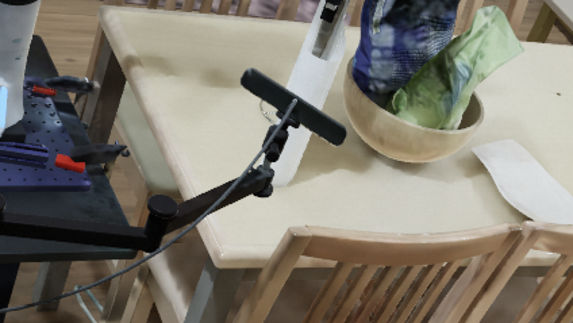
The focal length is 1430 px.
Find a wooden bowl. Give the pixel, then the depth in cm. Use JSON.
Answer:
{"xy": [384, 126], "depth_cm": 262.5}

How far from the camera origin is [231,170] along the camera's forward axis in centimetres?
253.9

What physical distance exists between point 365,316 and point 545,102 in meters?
0.88

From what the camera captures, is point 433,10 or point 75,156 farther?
point 433,10

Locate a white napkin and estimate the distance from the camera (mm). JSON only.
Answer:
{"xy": [530, 181], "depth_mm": 2792}

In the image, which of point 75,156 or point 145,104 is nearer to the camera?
point 75,156

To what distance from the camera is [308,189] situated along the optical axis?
2.57 metres

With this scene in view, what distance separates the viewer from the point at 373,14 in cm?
264.4

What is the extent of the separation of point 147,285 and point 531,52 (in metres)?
1.08

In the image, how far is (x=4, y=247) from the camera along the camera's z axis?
2.15m

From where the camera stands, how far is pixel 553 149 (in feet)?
9.76

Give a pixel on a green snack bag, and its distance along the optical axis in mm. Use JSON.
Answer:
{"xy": [466, 61], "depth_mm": 2652}

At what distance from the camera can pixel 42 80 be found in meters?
2.52

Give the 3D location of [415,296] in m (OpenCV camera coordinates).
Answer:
(0.225, 0.235, 2.490)

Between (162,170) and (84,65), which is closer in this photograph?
(162,170)

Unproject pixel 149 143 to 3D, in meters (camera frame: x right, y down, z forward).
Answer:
(-0.297, -0.038, 3.120)

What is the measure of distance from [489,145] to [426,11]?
0.31m

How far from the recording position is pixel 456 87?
2.69 meters

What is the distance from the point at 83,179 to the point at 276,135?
0.45m

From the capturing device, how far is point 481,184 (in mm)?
2771
